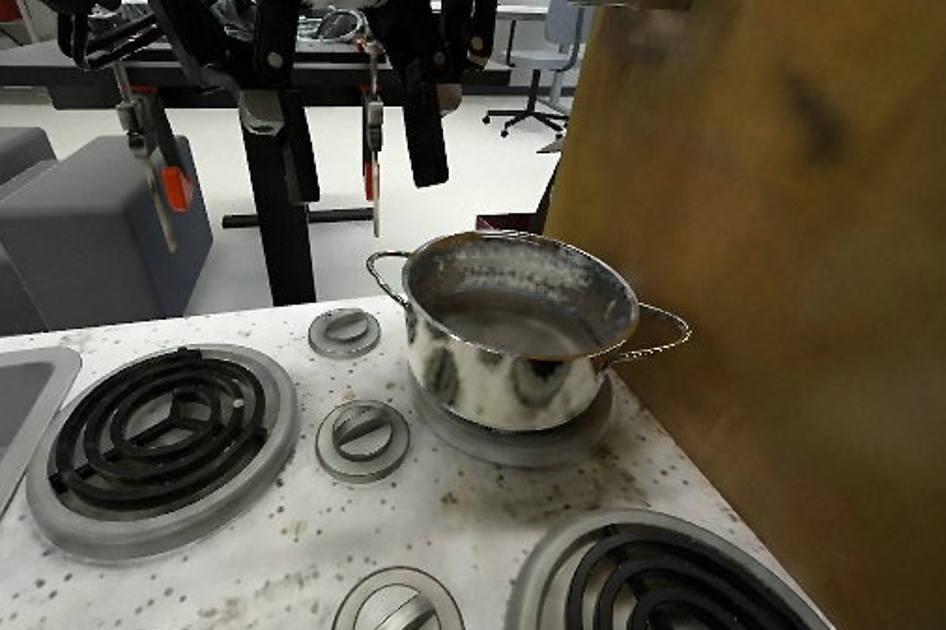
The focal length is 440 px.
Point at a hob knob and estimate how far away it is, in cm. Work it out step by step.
Location: (371, 429)
Edge pixels: (330, 433), (392, 433)
Apparent size = 392 − 330 = 62 px
True size ≈ 3.3 cm
Depth = focal length × true size ÷ apparent size = 440 × 3.3 ÷ 62 = 23.4 cm
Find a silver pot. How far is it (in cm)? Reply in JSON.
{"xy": [473, 311], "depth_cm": 31.8}
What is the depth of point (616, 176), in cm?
28.2
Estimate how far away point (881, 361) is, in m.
0.157
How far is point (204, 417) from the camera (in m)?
0.250
